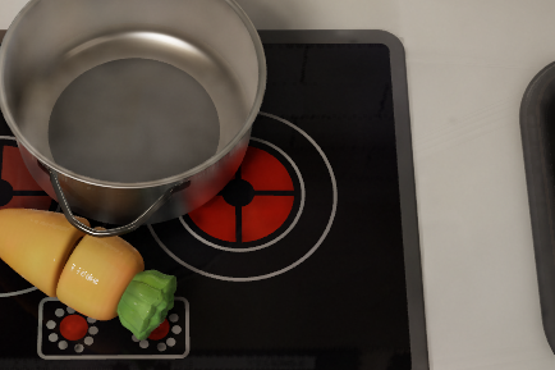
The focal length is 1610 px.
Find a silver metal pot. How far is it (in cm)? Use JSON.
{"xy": [132, 60], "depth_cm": 78.0}
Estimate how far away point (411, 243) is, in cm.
73.3
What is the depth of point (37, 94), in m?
0.769
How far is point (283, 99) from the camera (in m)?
0.770
